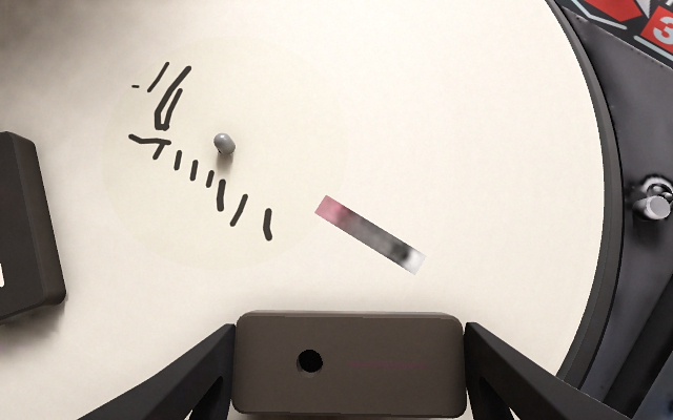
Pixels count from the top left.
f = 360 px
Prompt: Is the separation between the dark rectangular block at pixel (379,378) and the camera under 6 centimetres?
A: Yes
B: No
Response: B

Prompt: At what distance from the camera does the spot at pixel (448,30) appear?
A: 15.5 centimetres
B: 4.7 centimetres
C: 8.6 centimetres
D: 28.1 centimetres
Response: A

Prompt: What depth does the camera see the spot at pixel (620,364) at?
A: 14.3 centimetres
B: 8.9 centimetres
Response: A

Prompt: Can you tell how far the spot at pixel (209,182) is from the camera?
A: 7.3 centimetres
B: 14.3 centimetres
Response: B

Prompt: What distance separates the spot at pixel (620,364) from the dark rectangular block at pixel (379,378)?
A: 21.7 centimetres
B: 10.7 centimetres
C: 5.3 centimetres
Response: B

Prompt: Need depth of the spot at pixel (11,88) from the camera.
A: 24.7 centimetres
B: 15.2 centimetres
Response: B

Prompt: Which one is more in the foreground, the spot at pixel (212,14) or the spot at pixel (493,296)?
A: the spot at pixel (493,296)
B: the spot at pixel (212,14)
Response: A

